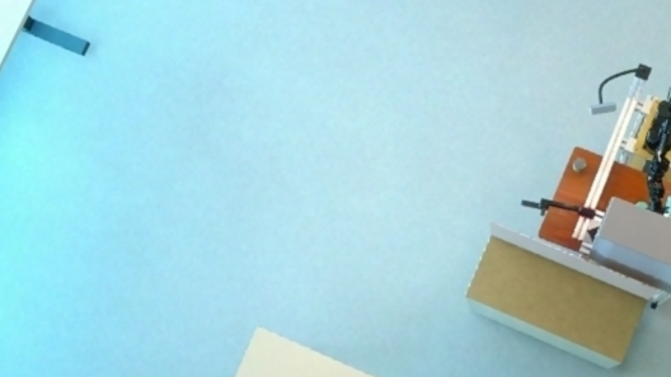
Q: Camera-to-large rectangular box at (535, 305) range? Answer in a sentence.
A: I'd estimate 4.22 m.
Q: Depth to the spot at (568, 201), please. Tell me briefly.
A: Close to 4.13 m.
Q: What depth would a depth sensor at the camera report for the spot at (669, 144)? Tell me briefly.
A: 3.95 m.
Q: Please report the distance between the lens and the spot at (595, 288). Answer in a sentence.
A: It's roughly 4.20 m from the lens.
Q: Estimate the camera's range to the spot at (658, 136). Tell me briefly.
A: Roughly 3.92 m from the viewpoint.
